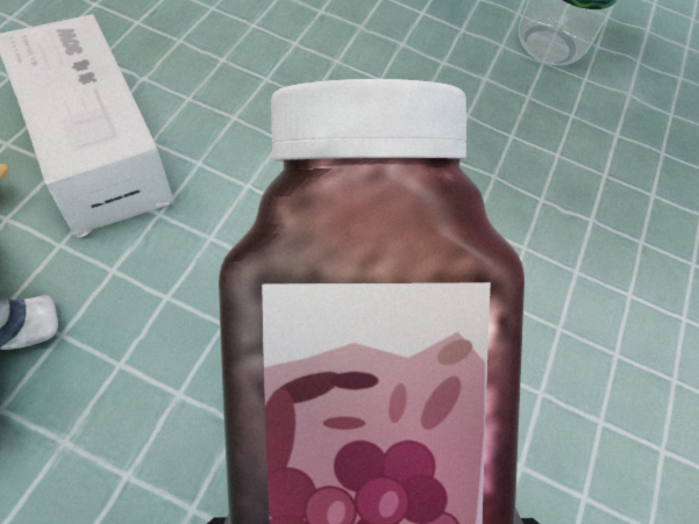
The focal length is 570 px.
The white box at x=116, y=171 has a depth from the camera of 13.2 inches.
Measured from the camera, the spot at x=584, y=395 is 13.7 inches away.
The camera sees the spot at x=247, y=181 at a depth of 15.7 inches.
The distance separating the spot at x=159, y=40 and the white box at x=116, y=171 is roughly 6.7 inches.
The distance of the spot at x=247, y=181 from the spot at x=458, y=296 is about 12.3 inches.
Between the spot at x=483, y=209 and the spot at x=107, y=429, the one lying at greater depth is the spot at x=107, y=429.
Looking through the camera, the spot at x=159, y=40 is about 17.8 inches away.
